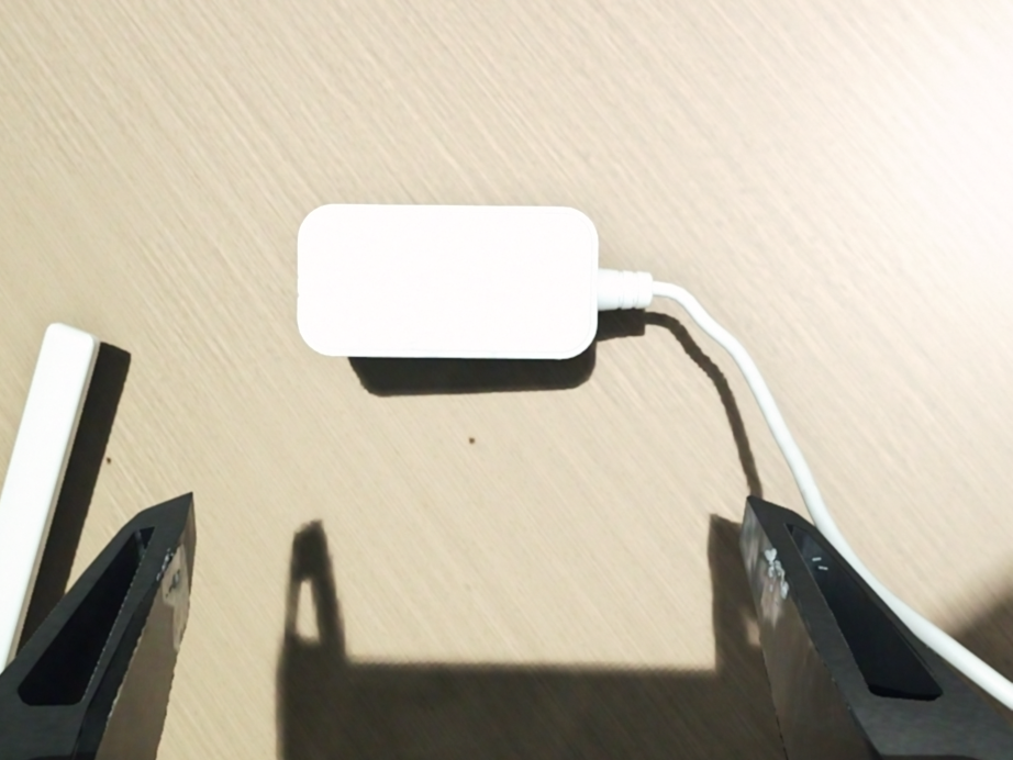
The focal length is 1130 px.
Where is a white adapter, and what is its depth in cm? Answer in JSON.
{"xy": [429, 250], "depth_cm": 20.9}
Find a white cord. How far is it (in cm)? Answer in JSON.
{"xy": [934, 641], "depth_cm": 15.2}
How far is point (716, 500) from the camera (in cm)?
24.3
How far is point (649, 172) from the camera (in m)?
0.244
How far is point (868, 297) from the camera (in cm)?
23.0
